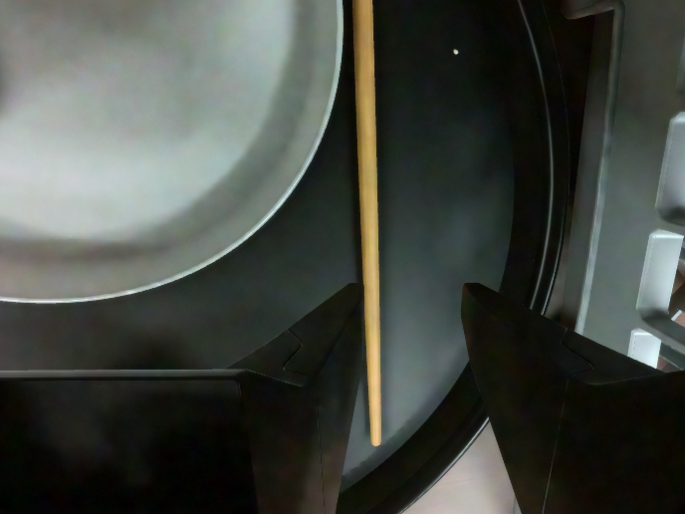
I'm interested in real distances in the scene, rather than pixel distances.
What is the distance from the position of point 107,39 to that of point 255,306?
0.111m

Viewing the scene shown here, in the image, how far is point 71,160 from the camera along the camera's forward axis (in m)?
0.152

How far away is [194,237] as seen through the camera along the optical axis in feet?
0.529

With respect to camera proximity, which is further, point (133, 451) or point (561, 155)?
point (561, 155)

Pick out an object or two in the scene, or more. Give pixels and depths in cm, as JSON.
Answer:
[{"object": "wooden chopstick", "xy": [371, 228], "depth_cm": 16.8}]

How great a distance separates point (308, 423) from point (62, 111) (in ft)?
0.480

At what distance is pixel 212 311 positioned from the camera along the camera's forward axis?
0.181m

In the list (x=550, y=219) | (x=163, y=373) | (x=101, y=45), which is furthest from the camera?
(x=550, y=219)

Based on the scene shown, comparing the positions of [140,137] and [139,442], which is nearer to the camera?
[139,442]

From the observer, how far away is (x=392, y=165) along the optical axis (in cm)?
16.8

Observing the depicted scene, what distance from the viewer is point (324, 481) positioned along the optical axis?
0.221ft

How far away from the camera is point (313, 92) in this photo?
14.4cm

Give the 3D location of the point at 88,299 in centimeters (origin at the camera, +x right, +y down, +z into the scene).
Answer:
(-8.5, 1.4, 14.9)

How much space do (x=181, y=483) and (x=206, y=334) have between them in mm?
150

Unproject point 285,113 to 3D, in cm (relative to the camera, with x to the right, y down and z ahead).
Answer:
(-2.0, -5.5, 15.3)

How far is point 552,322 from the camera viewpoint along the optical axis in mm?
74

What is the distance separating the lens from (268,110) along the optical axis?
0.499ft

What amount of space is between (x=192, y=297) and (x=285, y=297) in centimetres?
3.8
